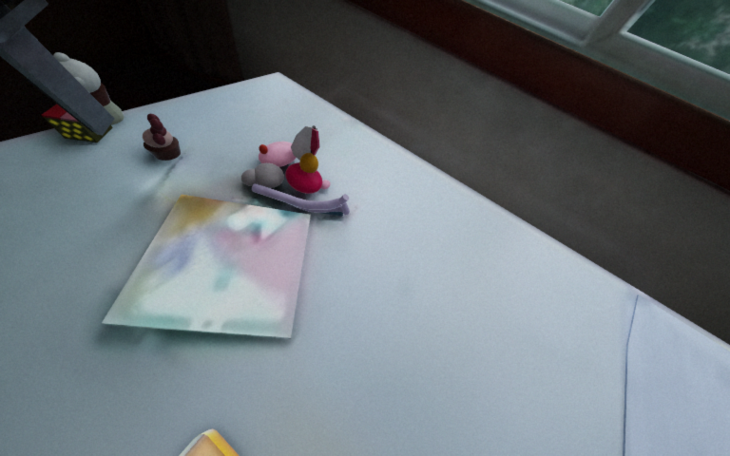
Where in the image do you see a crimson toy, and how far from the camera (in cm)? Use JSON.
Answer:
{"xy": [309, 180], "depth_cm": 25.4}

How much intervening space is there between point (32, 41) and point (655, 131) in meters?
1.195

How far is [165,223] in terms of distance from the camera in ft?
0.678

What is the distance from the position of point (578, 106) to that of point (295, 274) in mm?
1003

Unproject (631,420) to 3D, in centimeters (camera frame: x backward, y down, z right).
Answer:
(-20.4, 17.9, 24.9)

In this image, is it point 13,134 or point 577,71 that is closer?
point 577,71

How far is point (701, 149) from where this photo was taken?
0.621 metres

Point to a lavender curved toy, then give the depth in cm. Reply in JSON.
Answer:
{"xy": [315, 206], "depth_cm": 24.1}

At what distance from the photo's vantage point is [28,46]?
0.133 metres

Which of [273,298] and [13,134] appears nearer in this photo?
[273,298]

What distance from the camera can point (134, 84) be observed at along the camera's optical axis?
142.1 cm

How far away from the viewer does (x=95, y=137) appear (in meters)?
0.244

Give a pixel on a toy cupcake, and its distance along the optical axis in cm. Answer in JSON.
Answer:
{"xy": [158, 138], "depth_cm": 23.1}

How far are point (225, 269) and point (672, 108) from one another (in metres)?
1.123

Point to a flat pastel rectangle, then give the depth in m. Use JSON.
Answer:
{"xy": [220, 285], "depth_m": 0.187}

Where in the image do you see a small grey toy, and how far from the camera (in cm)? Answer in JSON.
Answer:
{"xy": [266, 179], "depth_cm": 24.8}

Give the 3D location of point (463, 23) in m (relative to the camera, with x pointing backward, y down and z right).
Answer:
(-0.735, -0.689, 0.331)

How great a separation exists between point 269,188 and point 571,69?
953 mm

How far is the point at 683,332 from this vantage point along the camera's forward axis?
27.8 centimetres

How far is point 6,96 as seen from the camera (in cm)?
114.8

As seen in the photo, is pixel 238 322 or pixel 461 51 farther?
pixel 461 51

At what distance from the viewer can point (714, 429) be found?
216 mm
